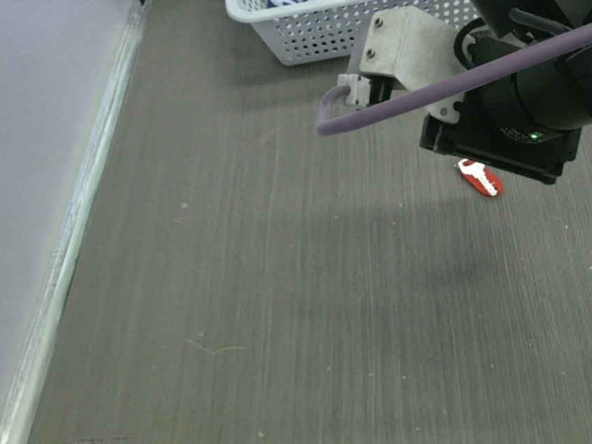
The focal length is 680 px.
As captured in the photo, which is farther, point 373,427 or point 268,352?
point 268,352

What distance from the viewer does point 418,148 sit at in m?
0.677

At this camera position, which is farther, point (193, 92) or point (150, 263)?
point (193, 92)

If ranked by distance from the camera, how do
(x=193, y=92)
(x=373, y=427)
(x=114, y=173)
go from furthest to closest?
(x=193, y=92) > (x=114, y=173) > (x=373, y=427)

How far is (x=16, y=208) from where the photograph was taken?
2.227ft

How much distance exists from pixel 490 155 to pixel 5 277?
46.9 cm

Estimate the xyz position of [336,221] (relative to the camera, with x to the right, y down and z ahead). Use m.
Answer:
(0.039, 0.000, 0.648)

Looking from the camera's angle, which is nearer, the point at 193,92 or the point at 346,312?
the point at 346,312

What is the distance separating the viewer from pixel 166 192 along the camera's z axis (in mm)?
720

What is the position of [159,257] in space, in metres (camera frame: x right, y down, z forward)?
(-0.135, 0.035, 0.671)

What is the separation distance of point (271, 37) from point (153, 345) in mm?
349

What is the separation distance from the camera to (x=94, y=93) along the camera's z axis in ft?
2.788

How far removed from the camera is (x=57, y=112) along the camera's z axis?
76.5 cm

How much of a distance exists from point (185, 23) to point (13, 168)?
0.320 m

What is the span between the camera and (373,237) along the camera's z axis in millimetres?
628

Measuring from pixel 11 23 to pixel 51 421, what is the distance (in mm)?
395

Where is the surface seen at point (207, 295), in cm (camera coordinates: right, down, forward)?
(-8.2, 6.9, 63.2)

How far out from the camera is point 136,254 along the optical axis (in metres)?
0.680

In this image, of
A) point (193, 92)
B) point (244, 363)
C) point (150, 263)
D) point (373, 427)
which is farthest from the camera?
point (193, 92)

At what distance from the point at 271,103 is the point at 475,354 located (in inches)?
14.54

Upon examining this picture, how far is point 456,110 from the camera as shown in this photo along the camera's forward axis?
0.431 metres

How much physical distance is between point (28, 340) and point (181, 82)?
342 mm

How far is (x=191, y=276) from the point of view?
25.57 inches
